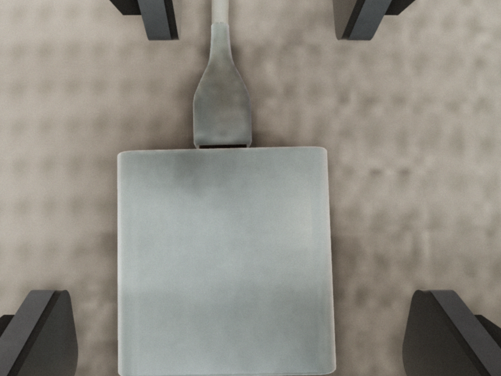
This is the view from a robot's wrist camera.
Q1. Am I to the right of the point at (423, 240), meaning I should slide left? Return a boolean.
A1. false

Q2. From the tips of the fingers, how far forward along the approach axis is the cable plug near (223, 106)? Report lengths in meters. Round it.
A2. roughly 0.03 meters

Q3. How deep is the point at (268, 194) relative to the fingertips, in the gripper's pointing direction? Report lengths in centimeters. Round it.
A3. roughly 1 centimeter

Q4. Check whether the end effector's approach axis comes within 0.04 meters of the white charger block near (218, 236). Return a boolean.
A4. true

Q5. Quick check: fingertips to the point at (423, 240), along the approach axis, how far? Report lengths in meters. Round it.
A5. roughly 0.03 meters

